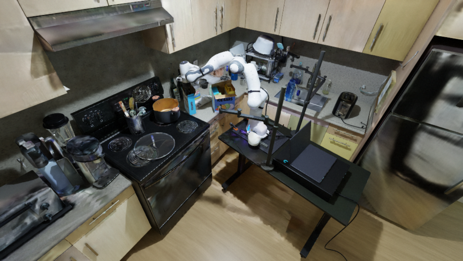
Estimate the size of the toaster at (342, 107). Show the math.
Real size ≈ 29.4 cm
Edges: (338, 117), (350, 92)
Apparent size = √((350 - 338)² + (117 - 92)²) = 28 px
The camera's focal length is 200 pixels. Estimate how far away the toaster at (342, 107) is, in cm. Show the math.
Distance from the camera = focal length × real size / apparent size = 200 × 29.4 / 28 = 210.0 cm
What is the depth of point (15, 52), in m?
0.923
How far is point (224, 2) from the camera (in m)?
1.987
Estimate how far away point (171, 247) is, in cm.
189.7
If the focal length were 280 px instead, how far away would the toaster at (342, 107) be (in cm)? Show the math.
Distance from the camera = focal length × real size / apparent size = 280 × 29.4 / 28 = 294.0 cm
